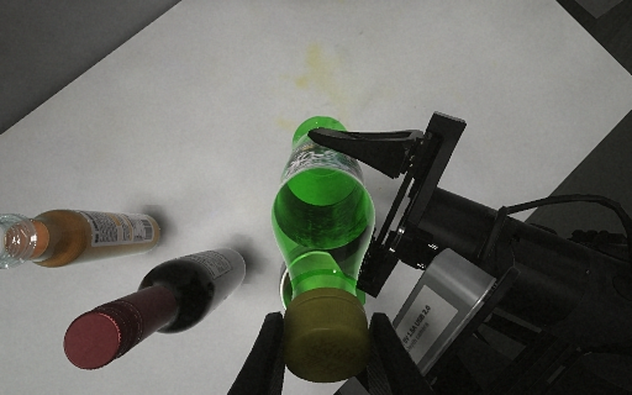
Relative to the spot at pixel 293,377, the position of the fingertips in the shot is higher.
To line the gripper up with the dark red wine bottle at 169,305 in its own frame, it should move 10.6cm left and 6.3cm down.
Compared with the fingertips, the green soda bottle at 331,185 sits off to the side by 0.4cm right.
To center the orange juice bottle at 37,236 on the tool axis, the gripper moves 21.7cm left and 3.0cm down.
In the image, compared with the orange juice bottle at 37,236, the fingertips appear lower.
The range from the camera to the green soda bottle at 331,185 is 13.9cm.
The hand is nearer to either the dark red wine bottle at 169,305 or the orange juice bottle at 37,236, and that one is the dark red wine bottle.
